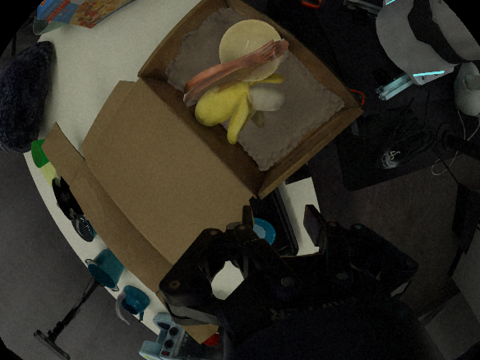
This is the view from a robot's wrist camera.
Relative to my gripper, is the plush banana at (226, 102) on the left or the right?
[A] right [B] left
B
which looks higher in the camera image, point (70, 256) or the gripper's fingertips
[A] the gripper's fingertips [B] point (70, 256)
A
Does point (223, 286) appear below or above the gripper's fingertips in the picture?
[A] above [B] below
B
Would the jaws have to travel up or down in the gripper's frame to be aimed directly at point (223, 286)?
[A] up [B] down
B
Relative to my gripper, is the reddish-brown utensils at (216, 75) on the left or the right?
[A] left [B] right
A
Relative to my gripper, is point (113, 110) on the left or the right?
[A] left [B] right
A
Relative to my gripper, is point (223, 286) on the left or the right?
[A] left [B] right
A
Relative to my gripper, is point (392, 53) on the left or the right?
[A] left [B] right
B
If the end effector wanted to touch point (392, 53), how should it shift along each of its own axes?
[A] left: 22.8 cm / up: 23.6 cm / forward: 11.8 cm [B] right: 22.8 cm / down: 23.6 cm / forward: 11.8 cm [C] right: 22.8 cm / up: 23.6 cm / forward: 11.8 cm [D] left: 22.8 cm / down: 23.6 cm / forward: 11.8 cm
C
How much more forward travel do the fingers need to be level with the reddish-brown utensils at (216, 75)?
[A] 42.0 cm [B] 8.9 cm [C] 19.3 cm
B
